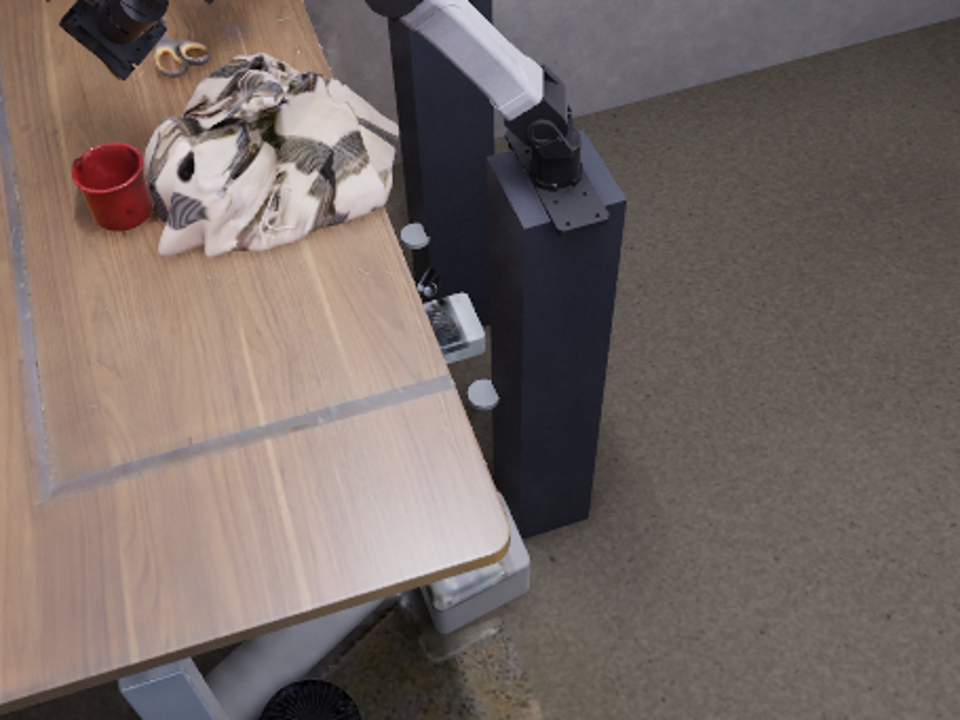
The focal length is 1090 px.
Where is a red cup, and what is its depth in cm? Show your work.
Location: (104, 176)
Opposite edges: (96, 145), (136, 226)
Span in pixels = √((136 - 96)² + (226 - 145)²) = 90 px
Actual span ≈ 11.5 cm
Depth = focal length × actual span / span in pixels = 1090 × 11.5 / 90 = 139.3 cm
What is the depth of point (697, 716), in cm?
183.7
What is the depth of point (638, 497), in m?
2.097
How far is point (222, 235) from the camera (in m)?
1.368
